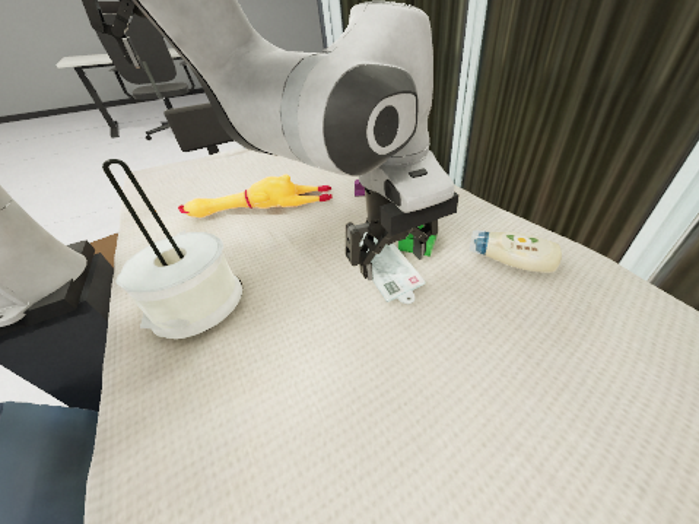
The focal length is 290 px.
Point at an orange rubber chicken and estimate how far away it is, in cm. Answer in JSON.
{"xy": [266, 191], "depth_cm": 64.8}
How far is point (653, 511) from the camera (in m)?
0.267
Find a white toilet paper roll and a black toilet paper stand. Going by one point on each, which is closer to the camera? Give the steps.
White toilet paper roll: pixel (168, 298), depth ~ 37.3 cm
Black toilet paper stand: pixel (107, 172), depth ~ 31.7 cm
Comparison: 31.7 < 37.3
Answer: black toilet paper stand
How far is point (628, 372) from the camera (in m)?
0.367
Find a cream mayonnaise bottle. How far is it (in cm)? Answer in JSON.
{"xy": [512, 253], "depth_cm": 49.4}
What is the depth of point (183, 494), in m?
0.283
